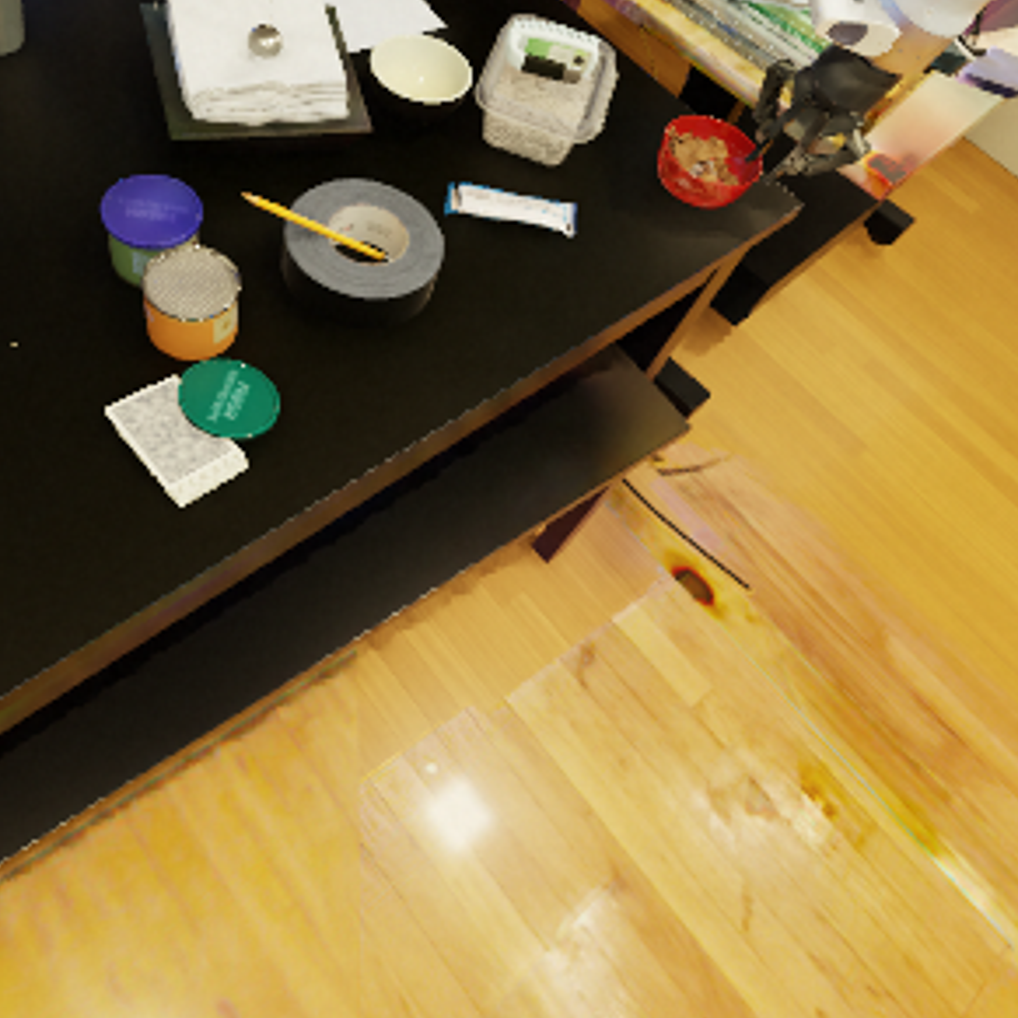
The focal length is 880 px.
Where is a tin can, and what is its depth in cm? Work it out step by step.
Pixel: (208, 306)
Endpoints: (190, 245), (190, 363)
Apparent size = 363 - 245 = 118 px
True size ≈ 10.5 cm
Depth = focal length × true size / apparent size = 880 × 10.5 / 118 = 78.3 cm
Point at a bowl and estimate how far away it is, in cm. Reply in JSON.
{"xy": [397, 75], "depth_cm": 101.4}
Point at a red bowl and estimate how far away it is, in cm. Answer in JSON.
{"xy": [739, 145], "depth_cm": 104.4}
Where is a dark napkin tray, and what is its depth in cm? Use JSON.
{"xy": [236, 134], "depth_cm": 89.3}
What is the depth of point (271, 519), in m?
0.730
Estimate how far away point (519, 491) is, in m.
1.125
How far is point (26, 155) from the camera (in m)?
0.890
